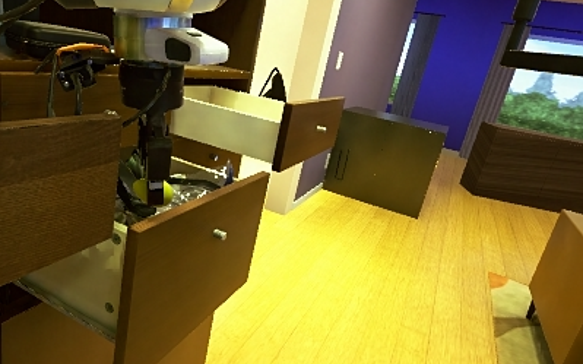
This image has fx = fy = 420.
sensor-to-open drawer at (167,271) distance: 19.4 inches.
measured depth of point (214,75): 36.0 inches.
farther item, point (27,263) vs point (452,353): Point (452,353).
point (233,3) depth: 41.3 inches.
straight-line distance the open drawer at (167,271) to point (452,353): 73.9 inches.
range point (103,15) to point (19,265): 25.5 inches.
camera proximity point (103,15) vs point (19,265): Point (19,265).
